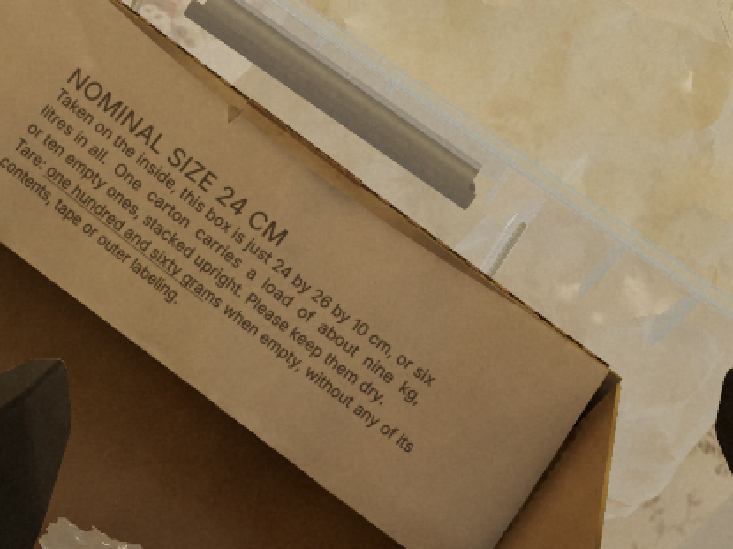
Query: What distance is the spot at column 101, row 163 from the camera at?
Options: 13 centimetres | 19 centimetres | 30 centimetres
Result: 30 centimetres
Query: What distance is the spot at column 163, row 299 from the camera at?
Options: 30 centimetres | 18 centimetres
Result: 30 centimetres
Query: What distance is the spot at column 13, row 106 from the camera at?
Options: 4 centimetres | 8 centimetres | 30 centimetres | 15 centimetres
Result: 30 centimetres
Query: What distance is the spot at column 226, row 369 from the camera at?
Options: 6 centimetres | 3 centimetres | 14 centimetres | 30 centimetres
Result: 30 centimetres
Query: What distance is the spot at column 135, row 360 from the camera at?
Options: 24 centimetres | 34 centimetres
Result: 34 centimetres
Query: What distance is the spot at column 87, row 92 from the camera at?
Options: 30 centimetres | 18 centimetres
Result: 30 centimetres
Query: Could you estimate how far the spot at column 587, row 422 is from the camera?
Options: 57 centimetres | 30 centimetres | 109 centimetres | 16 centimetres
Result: 30 centimetres
